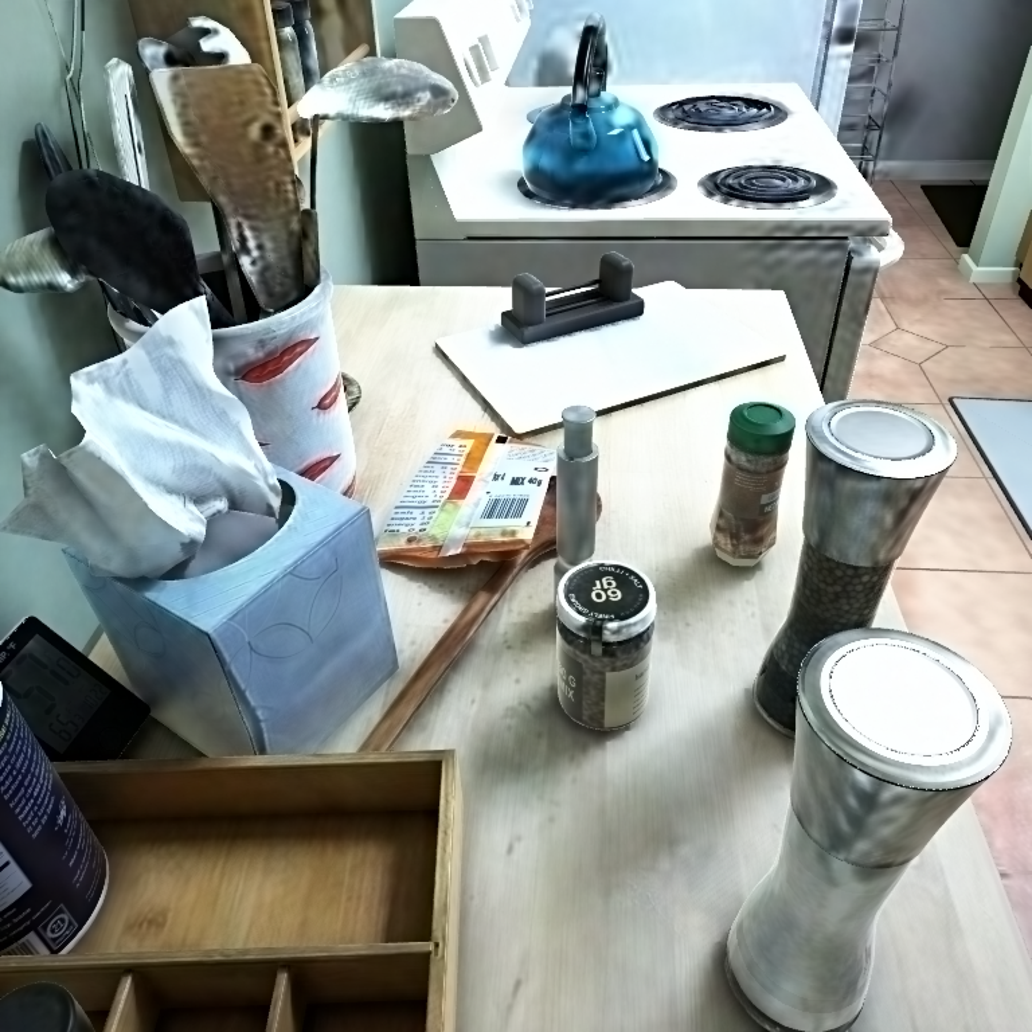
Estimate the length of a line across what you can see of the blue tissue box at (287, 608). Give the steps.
Real size ≈ 15.7 cm
Edges: (126, 675), (380, 571)
Apparent size = √((380 − 126)² + (675 − 571)²) = 274 px
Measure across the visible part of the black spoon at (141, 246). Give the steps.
Real size ≈ 12.8 cm
Edges: (53, 178), (232, 316)
Apparent size = √((232 − 53)² + (316 − 178)²) = 226 px
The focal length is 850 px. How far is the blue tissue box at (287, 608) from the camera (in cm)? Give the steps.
Distance = focal length × real size / apparent size = 850 × 15.7 / 274 = 48.7 cm
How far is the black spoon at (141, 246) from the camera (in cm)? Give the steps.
Distance = focal length × real size / apparent size = 850 × 12.8 / 226 = 48.1 cm
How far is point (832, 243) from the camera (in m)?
1.13
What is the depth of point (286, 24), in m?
0.70
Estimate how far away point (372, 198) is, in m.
1.22
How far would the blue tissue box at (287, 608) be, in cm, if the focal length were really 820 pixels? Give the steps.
Distance = focal length × real size / apparent size = 820 × 15.7 / 274 = 47.0 cm
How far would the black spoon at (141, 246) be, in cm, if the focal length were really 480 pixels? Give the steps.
Distance = focal length × real size / apparent size = 480 × 12.8 / 226 = 27.2 cm
